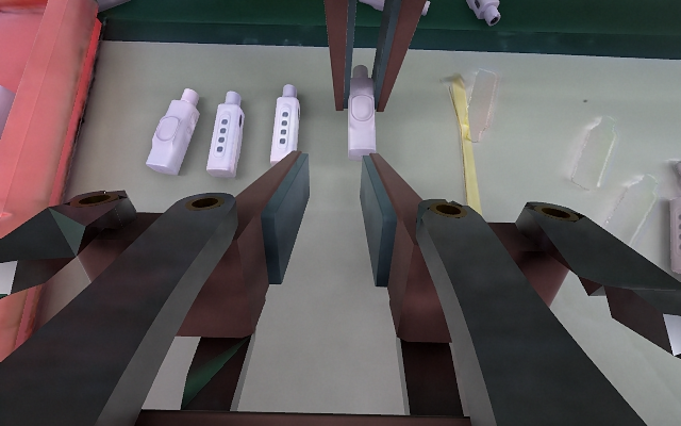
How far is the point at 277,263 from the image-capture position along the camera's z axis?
5.7 centimetres

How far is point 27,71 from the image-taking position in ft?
0.453

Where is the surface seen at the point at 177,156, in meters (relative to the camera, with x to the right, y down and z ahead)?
(-0.098, -0.034, 0.149)

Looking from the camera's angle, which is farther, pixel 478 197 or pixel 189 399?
pixel 478 197

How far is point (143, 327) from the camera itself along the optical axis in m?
0.020

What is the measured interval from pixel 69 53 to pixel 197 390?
8.71 inches

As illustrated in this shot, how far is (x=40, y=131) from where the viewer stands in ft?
0.439

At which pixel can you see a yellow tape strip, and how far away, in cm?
[458,98], 17.4 cm

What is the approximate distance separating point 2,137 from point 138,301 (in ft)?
0.625

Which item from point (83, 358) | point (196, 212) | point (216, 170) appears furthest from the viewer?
point (216, 170)

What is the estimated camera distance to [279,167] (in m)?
0.081

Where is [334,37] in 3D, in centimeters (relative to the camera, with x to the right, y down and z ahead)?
(-0.2, -7.1, 10.1)

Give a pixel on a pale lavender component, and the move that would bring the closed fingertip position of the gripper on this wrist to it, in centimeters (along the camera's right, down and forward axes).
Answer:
(167,148), offset (-9.8, -2.2, 3.7)

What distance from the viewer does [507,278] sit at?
2.7cm

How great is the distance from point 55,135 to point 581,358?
0.224m

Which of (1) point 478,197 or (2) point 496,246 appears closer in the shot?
(2) point 496,246

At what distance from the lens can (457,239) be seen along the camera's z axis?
1.32 inches

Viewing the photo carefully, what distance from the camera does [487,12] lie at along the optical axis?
0.643 feet

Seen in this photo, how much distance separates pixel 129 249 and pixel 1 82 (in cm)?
24.2
